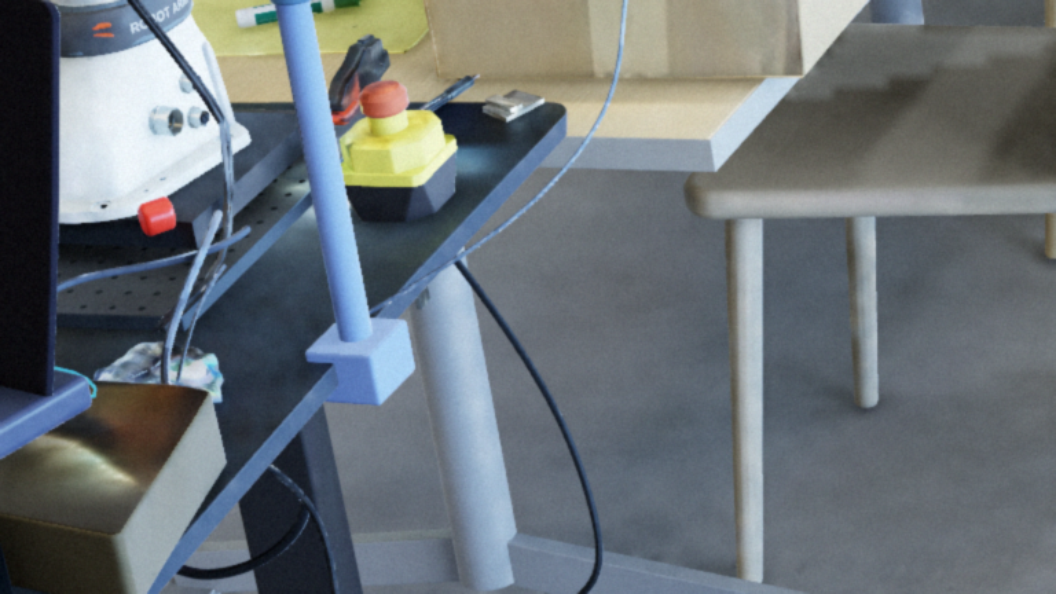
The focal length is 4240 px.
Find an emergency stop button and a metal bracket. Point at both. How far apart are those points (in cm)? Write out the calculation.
Emergency stop button: pixel (396, 149), depth ≈ 327.4 cm
Metal bracket: pixel (502, 109), depth ≈ 346.3 cm
Offset in the image plane ≈ 9.0 cm
Depth offset = 346.3 − 327.4 = 18.9 cm
Total distance = √(offset in the image plane² + depth offset²) = √(9.0² + 18.9²) = 20.9 cm
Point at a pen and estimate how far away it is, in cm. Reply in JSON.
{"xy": [464, 84], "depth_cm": 352.2}
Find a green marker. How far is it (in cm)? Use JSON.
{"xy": [246, 17], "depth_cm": 391.2}
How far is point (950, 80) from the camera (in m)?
4.28
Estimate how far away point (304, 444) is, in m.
3.59
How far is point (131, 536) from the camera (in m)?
2.78
